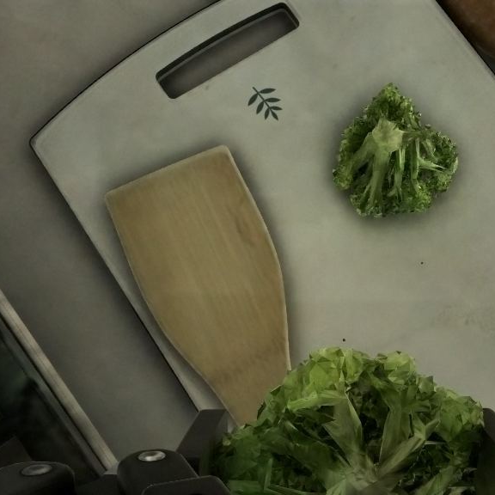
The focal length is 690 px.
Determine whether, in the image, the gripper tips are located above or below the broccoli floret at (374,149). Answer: Below.
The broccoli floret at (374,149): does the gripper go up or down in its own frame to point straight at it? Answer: up
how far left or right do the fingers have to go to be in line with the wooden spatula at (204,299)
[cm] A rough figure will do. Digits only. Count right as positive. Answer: -6
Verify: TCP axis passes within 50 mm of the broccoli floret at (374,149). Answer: No.
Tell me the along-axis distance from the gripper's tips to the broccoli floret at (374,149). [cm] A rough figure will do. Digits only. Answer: 14
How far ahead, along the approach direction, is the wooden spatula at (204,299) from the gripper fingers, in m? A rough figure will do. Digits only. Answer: 0.14
